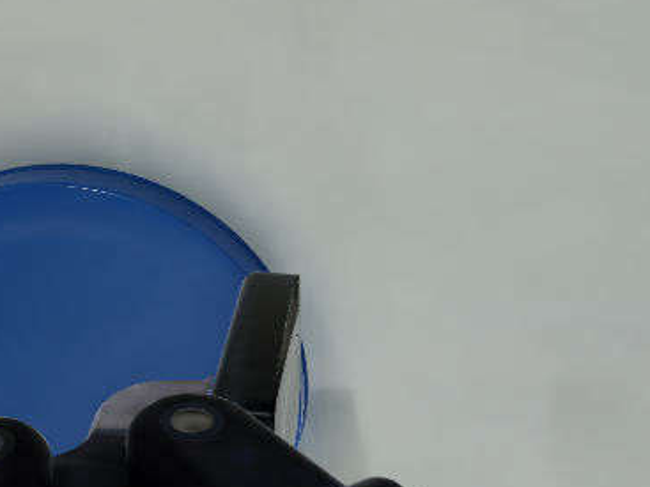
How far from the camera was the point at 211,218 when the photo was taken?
196mm

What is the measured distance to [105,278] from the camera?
19.5 centimetres

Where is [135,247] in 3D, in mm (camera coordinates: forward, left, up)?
(192, 30, -1)

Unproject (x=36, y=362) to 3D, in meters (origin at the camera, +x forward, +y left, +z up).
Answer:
(0.201, 0.048, -0.020)

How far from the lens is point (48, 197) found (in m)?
0.189

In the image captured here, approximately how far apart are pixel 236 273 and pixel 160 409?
78 millimetres

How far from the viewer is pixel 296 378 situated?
157 mm

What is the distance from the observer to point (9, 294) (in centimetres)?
19.7

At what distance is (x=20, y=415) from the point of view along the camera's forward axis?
206 mm

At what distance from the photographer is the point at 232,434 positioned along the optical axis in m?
0.112

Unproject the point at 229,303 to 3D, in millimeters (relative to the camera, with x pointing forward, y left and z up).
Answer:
(194, 15, -10)

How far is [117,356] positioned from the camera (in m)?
0.200

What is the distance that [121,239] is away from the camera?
0.629 feet
